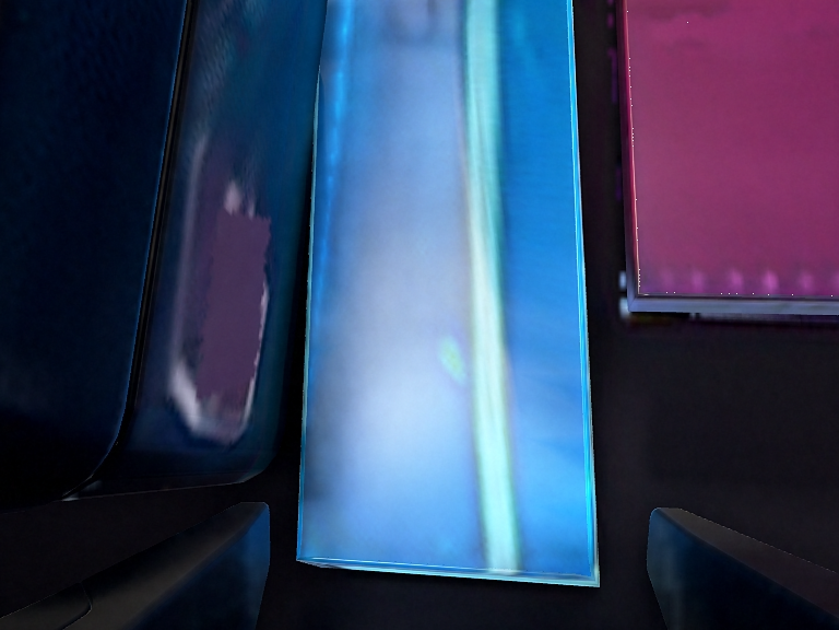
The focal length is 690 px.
Q1. How far must I push the gripper forward so the fingertips line up with the blue rectangular block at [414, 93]? Use a full sentence.
A1. The remaining forward travel before the fingers are even with the blue rectangular block is 1.8in.

Q2. how far do my fingers have to go to hit point [388, 432], each way
Use a full sentence.
A2. To bring the fingertips to point [388, 432], the gripper must move 0.5in left, 0.4in up and 0.7in forward.

Q3. How far are the fingers' ends from point [165, 502]? Use a full sentence.
A3. Distance from the claw tips to point [165, 502] is estimated at 2.4in.

Q4. Measure the sideways offset of the blue rectangular block from the jaws. Use a full sentence.
A4. The side-to-side move that centers the gripper on the blue rectangular block is 0.3in left.

